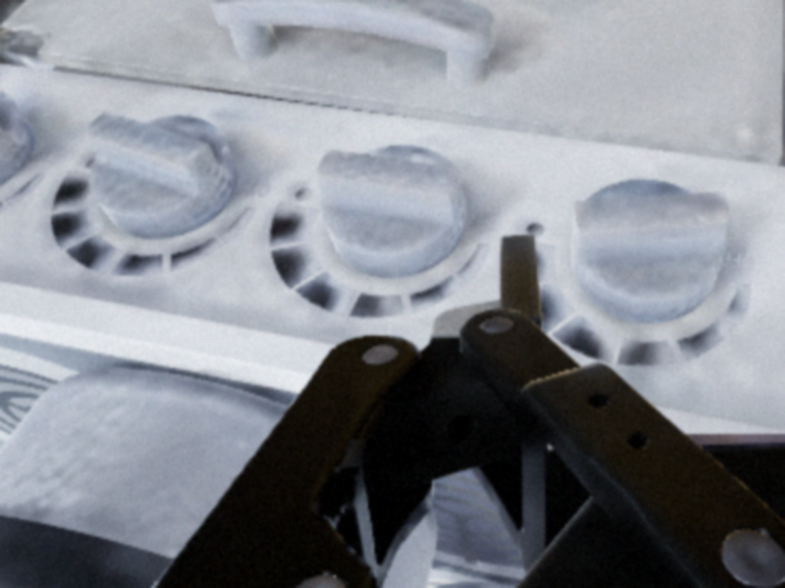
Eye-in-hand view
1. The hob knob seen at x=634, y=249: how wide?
Approximately 3.9 cm.
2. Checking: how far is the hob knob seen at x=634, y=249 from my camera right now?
Approximately 19.6 cm.
